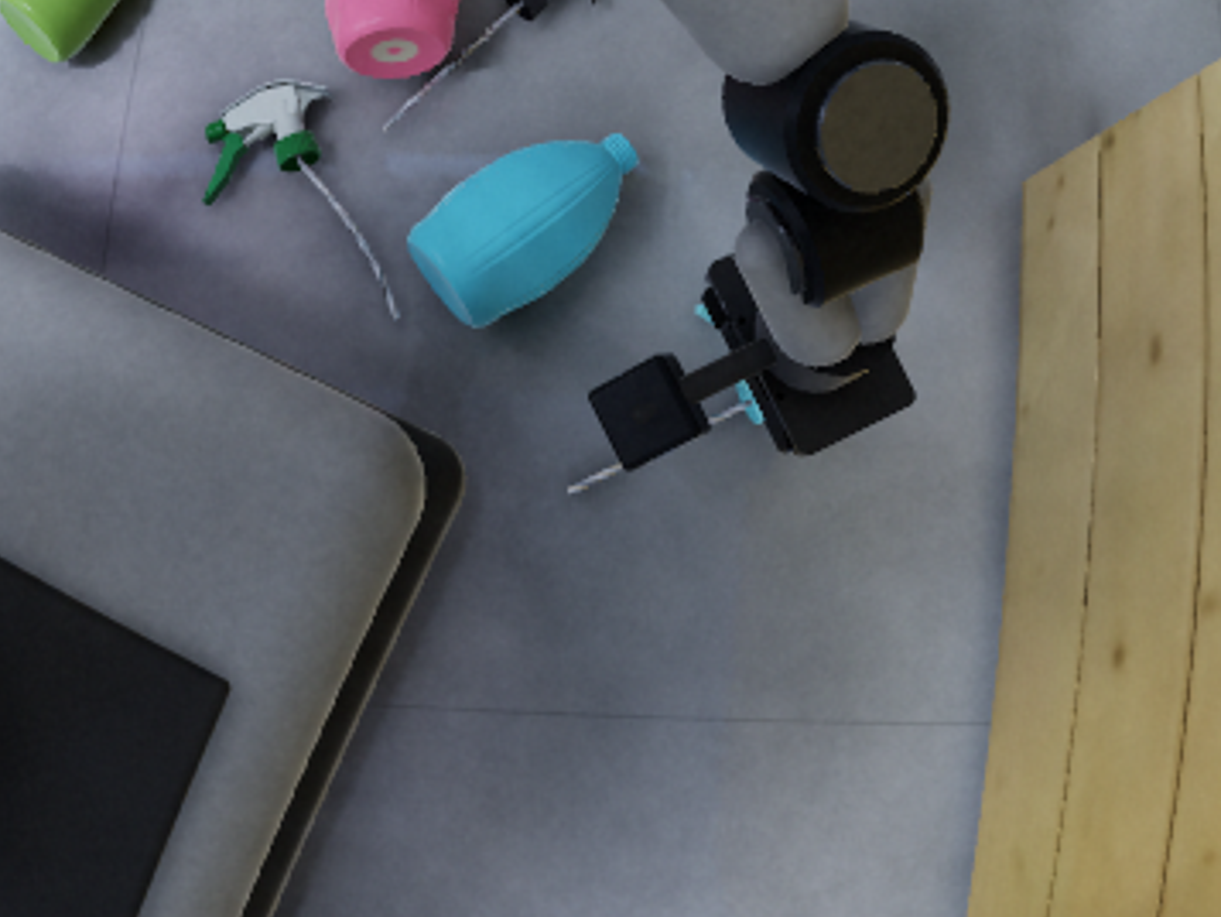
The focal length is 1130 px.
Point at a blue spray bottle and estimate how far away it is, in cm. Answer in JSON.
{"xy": [466, 241], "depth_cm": 60.3}
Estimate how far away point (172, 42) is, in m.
0.670
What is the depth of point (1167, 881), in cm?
48.7
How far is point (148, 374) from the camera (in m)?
0.471
